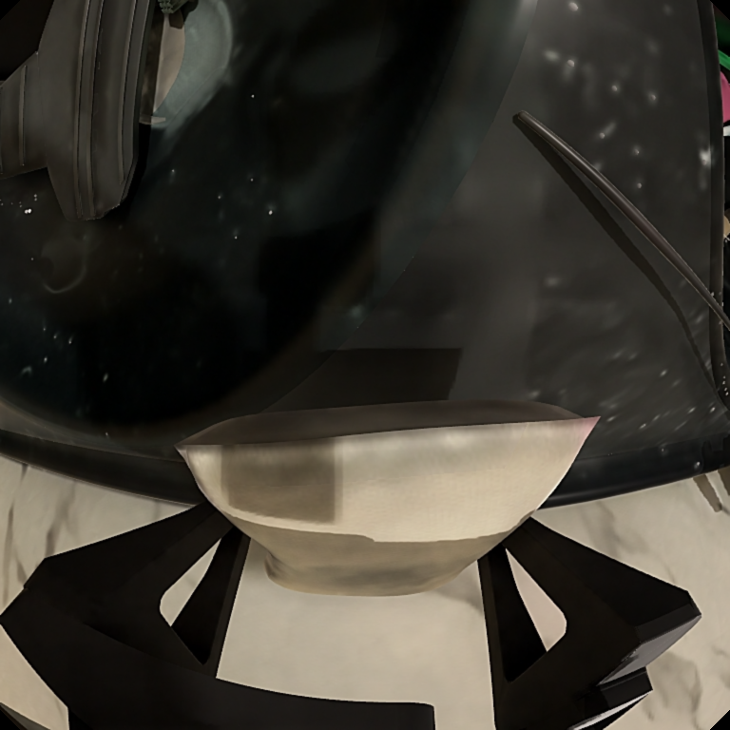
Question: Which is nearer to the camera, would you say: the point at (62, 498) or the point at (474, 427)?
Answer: The point at (474, 427)

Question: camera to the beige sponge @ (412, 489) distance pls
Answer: 5.6 centimetres

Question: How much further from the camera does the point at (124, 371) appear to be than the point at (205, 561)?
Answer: 5.3 centimetres

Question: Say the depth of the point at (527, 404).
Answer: 6.5 centimetres

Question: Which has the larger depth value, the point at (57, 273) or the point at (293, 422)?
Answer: The point at (57, 273)

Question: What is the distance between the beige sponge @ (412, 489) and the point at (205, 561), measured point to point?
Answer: 17.8 centimetres

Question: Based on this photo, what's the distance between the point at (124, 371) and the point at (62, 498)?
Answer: 12.7 centimetres

